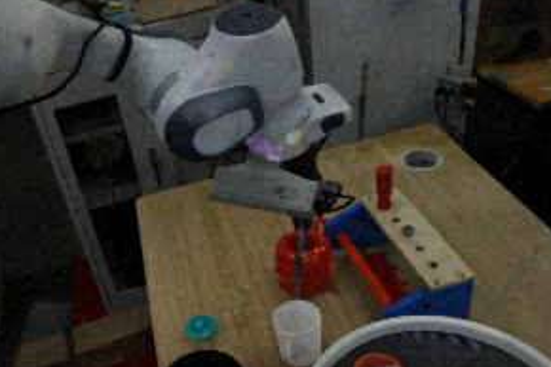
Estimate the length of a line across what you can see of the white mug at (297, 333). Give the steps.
True size ≈ 6.8 cm
Endpoints: (275, 333), (320, 333)
Size in pixels = 320 - 275 = 45 px
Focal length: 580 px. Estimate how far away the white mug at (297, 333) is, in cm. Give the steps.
Distance from the camera = focal length * true size / size in pixels = 580 * 6.8 / 45 = 87.6 cm
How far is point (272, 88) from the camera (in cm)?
60.8
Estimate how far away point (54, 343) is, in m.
2.18
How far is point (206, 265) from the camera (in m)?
1.15
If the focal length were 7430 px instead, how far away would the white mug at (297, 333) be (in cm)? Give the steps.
Distance from the camera = focal length * true size / size in pixels = 7430 * 6.8 / 45 = 1122.8 cm
